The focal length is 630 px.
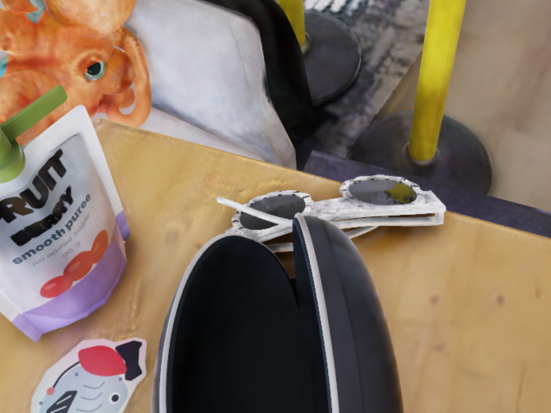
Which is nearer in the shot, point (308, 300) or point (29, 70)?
point (308, 300)

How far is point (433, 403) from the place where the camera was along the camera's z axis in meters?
0.286

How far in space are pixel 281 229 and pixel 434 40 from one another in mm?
961

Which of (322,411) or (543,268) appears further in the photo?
(543,268)

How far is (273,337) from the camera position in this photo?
0.303 m

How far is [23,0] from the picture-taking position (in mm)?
1025

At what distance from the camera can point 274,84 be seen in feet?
4.541

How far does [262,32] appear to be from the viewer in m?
1.293

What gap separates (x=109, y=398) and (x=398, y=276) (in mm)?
155

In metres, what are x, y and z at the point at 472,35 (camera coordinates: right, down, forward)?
(0.551, -0.477, 1.756)

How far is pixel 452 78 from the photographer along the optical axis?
1.670 m

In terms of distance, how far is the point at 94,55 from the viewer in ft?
3.216

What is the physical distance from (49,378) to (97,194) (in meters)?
0.095

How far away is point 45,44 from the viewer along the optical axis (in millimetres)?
949

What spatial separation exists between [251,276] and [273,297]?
0.015 m

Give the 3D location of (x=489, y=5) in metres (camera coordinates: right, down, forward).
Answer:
(0.618, -0.578, 1.817)

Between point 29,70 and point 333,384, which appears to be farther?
point 29,70
